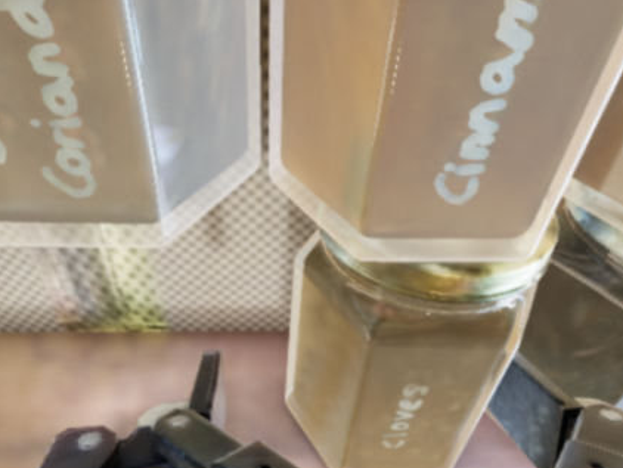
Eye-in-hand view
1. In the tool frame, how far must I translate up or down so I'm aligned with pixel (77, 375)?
down: 2.3 centimeters
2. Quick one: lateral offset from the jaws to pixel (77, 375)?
left: 11.1 centimeters
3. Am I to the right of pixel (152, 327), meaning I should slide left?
yes
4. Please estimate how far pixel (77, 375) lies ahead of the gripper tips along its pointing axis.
3.7 centimeters
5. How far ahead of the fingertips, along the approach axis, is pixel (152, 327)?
5.7 centimeters
